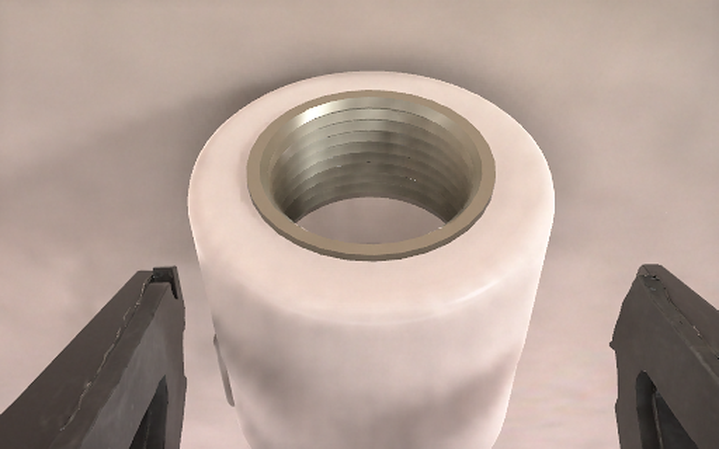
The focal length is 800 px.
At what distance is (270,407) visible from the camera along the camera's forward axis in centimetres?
9.5

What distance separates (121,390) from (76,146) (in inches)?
1.87

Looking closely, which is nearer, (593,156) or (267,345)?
(267,345)

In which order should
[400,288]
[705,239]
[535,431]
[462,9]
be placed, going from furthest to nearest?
[535,431]
[705,239]
[462,9]
[400,288]

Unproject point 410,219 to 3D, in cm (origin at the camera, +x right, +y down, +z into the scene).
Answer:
(0.7, -0.1, 11.2)

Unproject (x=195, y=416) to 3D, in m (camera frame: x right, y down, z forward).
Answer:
(-0.035, 0.041, 0.169)

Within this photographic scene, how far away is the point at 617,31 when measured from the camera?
0.340 ft

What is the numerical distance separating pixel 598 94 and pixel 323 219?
4.2 centimetres

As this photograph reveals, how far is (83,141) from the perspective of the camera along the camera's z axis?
0.115 m

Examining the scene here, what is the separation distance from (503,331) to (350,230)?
34 mm

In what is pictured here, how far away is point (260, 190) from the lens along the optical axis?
0.287 ft

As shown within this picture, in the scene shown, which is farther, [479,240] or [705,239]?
[705,239]

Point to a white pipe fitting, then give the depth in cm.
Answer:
(403, 264), 8.1 cm

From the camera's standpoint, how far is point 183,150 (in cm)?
11.7

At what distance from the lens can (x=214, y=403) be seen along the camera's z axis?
165mm

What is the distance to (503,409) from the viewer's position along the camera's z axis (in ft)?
0.354

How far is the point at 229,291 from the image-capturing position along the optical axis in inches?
3.28
